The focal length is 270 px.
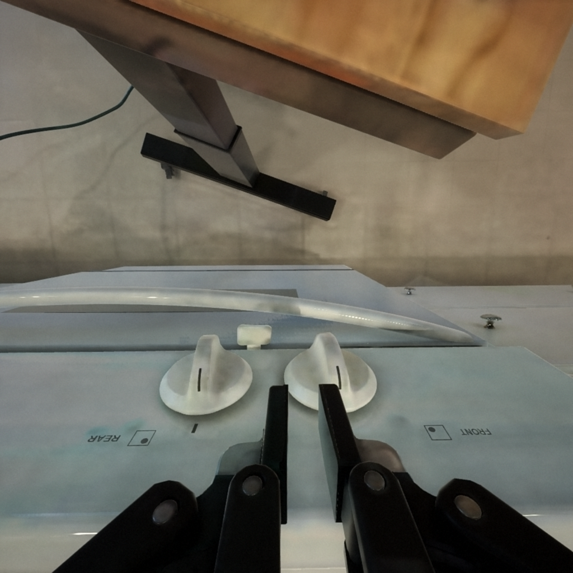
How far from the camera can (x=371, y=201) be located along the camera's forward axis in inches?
37.97

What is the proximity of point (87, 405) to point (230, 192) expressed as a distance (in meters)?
0.90

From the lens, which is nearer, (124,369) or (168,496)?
(168,496)

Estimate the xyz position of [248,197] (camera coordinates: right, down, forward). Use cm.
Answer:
(-13.5, -31.4, 96.2)

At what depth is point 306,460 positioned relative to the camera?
0.13 meters

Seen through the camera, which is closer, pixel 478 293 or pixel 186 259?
pixel 478 293

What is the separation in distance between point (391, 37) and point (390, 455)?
19.6 cm

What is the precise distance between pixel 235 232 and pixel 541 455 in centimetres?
94.6

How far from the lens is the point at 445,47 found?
0.15 m

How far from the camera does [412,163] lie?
3.096ft

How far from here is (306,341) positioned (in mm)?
256

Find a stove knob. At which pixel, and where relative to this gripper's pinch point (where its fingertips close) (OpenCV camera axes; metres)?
[214, 390], offset (-0.046, 0.009, 0.040)

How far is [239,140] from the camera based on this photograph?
1.684ft

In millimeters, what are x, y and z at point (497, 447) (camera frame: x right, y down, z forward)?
(102, 78, 132)

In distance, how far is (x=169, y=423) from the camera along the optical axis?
0.15 metres

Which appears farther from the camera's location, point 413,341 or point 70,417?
point 413,341

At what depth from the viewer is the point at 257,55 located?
7.19 inches

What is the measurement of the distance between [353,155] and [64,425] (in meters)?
1.01
